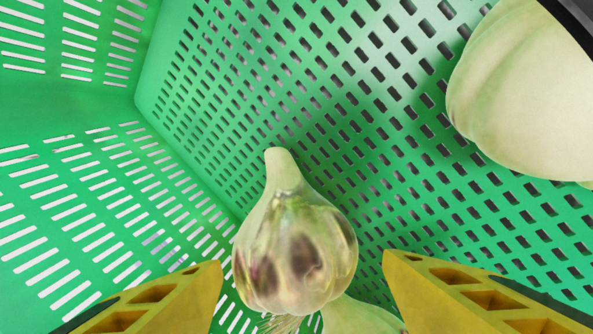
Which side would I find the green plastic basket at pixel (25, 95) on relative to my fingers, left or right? left
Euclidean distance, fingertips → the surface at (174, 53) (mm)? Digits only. 149
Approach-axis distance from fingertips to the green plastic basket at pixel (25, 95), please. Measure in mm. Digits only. 39
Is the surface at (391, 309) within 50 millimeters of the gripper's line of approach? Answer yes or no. No
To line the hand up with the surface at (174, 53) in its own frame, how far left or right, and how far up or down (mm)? 81 left, 110 up
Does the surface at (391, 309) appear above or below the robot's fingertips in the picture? Below
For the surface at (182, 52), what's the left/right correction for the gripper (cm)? 7.5 left
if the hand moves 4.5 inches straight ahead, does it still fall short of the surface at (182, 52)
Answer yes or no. No
